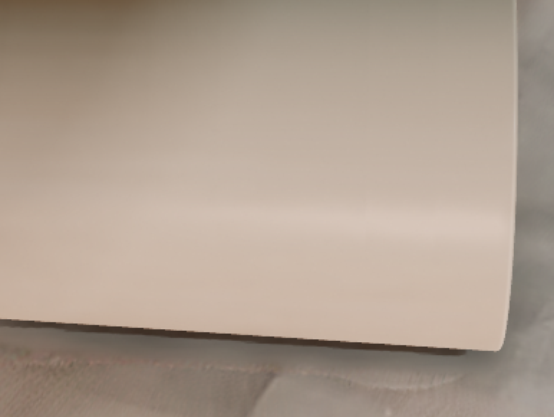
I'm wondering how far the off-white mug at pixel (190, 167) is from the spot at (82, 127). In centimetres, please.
2.1 centimetres
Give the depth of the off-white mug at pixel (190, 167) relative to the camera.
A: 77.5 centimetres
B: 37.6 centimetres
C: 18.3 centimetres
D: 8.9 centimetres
B
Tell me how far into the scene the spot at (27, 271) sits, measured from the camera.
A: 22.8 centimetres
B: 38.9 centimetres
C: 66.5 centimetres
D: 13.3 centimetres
B
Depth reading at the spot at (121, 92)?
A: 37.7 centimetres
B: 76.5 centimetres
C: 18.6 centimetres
A
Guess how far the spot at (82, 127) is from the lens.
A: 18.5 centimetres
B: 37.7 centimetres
B
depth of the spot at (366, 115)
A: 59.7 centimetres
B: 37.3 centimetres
B
